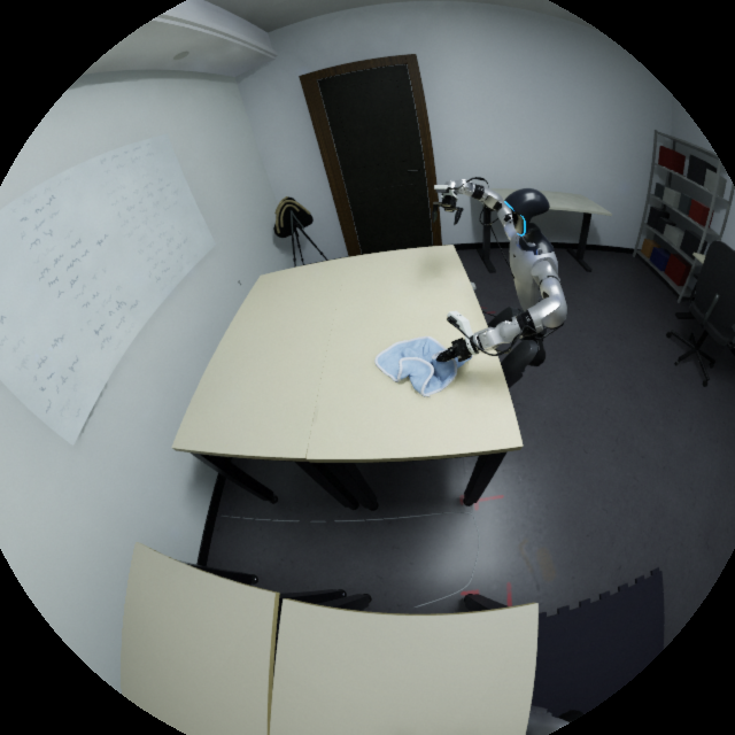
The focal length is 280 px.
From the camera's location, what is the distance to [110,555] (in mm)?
653

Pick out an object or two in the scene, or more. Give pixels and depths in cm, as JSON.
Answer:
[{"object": "light blue towel", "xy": [420, 368], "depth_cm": 85.6}]

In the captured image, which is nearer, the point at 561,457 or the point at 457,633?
the point at 457,633

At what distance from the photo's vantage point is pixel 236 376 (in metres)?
1.051

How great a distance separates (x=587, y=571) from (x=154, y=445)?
2249 millimetres

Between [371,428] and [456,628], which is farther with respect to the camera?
[371,428]

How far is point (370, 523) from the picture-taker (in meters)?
1.290

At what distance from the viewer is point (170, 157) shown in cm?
108.5

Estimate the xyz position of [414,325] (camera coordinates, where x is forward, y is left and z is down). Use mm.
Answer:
(1035, -173, -156)

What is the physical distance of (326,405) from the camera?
869 millimetres

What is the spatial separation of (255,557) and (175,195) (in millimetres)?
2160

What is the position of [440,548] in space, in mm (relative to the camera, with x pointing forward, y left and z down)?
(1134, -351, 870)

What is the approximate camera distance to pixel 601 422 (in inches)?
51.68

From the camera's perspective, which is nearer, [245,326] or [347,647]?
[347,647]

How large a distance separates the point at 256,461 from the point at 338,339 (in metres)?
1.099

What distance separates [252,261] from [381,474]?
1949 millimetres

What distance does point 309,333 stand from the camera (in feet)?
3.697

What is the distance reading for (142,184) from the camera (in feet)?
3.086
